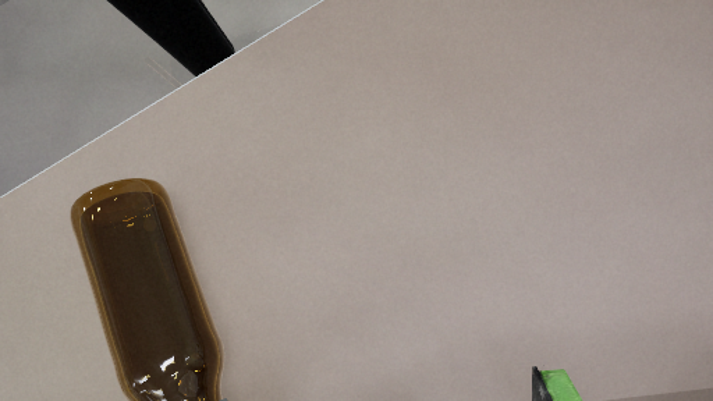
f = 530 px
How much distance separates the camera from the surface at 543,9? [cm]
Approx. 31.2 centimetres
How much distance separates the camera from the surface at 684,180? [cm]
Approx. 27.9 centimetres
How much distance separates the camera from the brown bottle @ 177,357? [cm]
Approx. 25.5 centimetres
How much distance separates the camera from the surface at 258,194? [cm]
Approx. 31.7 centimetres
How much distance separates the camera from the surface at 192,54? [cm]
Approx. 101.1 centimetres
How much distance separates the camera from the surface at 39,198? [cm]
Approx. 34.2 centimetres
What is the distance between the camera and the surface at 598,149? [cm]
Approx. 29.0 centimetres
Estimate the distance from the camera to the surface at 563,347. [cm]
Approx. 27.2 centimetres
